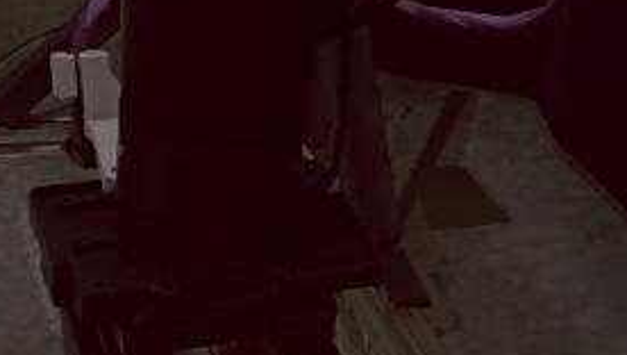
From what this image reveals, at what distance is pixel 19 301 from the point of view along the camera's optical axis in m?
1.125

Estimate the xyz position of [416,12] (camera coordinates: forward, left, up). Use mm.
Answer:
(498, -35, 57)

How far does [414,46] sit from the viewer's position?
1545mm

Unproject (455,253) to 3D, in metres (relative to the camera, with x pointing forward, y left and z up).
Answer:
(1.266, -0.125, -0.067)

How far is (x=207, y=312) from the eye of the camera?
1.408ft

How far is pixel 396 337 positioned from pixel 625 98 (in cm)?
42.1

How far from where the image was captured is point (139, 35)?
0.395m

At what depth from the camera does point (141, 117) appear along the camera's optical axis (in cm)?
41.6

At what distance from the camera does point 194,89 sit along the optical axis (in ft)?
1.290

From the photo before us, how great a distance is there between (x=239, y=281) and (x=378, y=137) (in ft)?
2.415

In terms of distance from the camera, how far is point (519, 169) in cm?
144.4

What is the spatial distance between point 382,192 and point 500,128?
1.377 ft

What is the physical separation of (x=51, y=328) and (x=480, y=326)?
1.128 ft

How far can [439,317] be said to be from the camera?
3.810ft

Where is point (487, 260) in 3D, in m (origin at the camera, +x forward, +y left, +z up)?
(1.259, -0.152, -0.073)

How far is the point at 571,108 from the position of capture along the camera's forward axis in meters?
1.463

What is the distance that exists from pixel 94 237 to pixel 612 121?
1.006m
